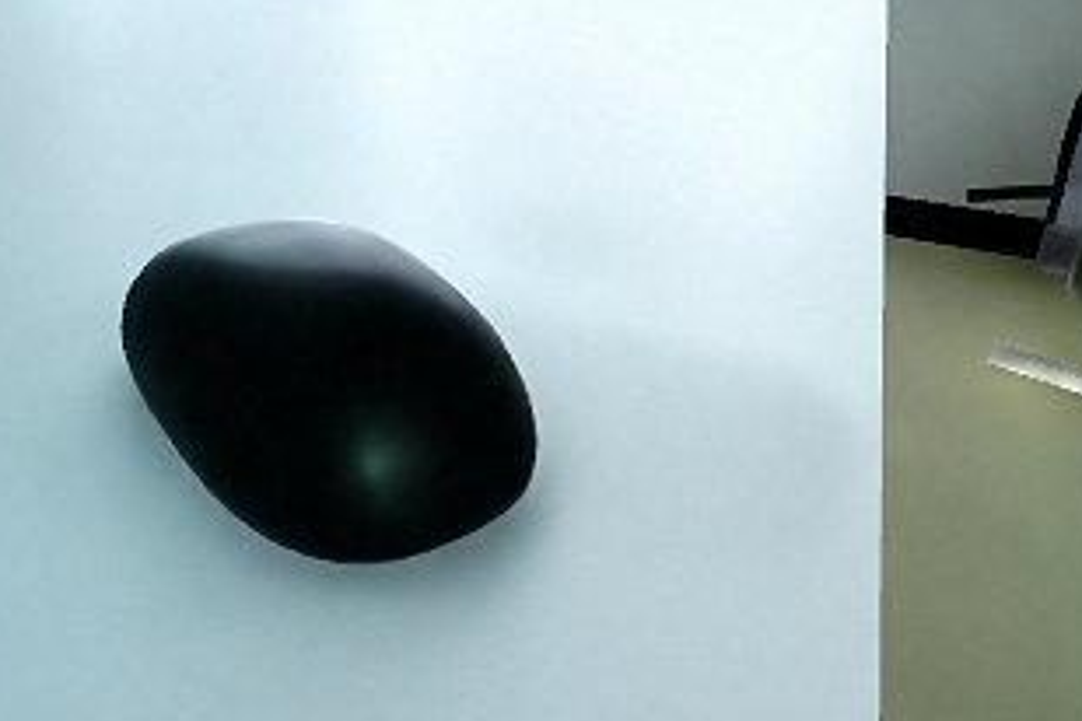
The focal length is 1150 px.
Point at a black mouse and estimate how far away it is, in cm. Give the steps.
Location: (362, 453)
Edge pixels: (196, 476), (459, 294)
Span in the image = √((459 - 196)² + (476 - 294)²) = 320 px
True span ≈ 5.8 cm
Distance = focal length × true span / span in the image = 1150 × 5.8 / 320 = 20.8 cm
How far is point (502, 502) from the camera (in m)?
0.204
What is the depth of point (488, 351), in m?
0.211
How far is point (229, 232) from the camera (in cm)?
24.4
